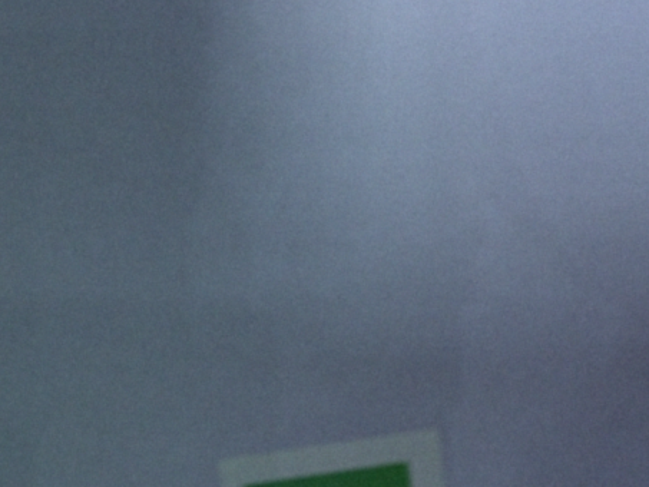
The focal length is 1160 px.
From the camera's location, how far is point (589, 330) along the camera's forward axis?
8.1 centimetres

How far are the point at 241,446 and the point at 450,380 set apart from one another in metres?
0.015

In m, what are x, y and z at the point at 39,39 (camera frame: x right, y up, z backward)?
(-0.018, 0.013, -0.070)

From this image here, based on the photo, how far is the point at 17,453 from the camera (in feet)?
0.268

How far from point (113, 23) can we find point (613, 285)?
3.7 centimetres

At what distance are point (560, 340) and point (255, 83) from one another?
28 mm

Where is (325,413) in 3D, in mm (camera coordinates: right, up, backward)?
(0, -12, -82)

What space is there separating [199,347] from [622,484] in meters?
0.032

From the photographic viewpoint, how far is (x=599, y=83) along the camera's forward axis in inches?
2.92

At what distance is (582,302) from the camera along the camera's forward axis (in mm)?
80

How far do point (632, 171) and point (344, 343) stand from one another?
0.022 metres

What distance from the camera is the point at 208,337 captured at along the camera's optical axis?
0.260 feet

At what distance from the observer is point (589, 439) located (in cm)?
8.4

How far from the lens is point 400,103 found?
2.91 inches

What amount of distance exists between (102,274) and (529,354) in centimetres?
3.0

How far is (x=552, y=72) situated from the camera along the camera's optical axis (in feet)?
0.242

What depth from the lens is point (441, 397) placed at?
0.082 metres

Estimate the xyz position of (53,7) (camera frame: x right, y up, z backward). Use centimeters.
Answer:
(-1.7, 1.4, -7.0)
